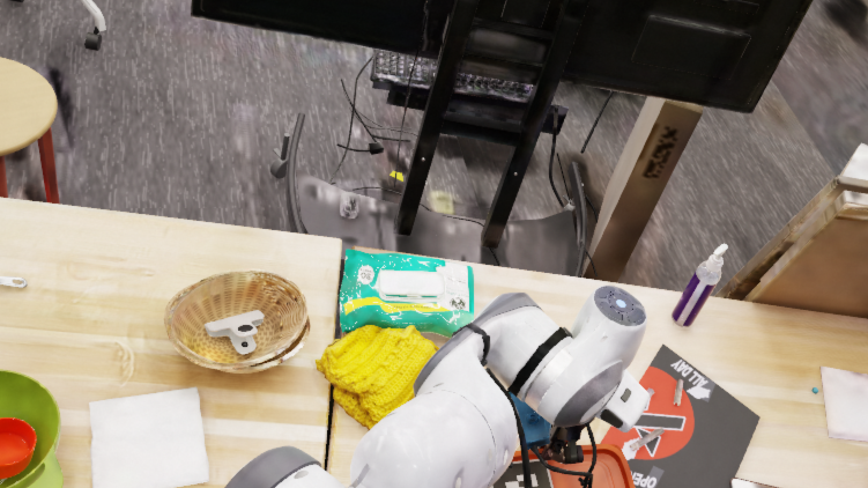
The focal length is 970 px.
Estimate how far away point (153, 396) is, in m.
1.430
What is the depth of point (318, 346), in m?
1.584
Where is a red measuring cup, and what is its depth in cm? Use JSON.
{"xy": [8, 457], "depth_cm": 128.7}
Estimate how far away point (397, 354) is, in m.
1.556
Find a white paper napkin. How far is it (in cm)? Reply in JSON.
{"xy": [124, 445], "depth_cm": 136.3}
